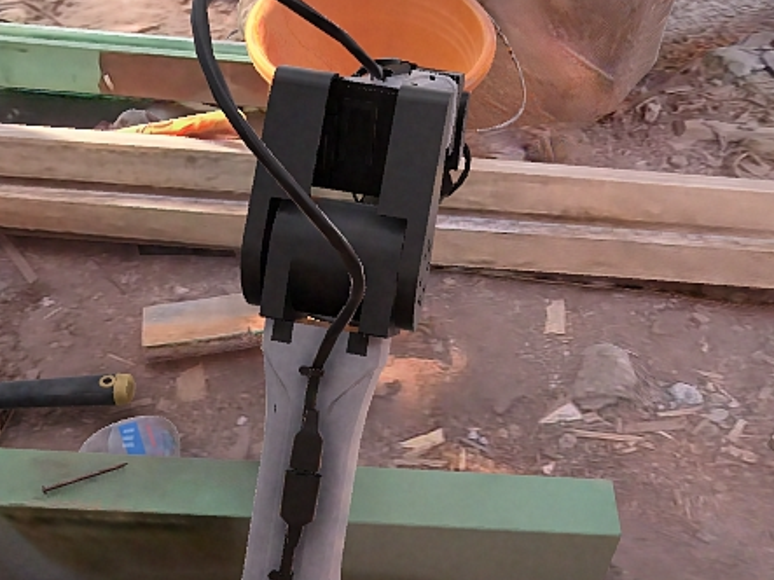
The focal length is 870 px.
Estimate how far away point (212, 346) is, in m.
0.82
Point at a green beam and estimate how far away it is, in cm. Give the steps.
Location: (21, 65)
Edges: (47, 88), (52, 26)
Span in the image = √((52 − 47)² + (88 − 26)²) = 62 px
Physical span ≈ 7.4 cm
Depth = focal length × physical span ÷ span in the image = 870 × 7.4 ÷ 62 = 103.8 cm
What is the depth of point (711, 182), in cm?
89.6
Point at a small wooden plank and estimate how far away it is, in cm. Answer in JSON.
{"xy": [161, 334], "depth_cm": 81.3}
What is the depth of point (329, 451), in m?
0.45
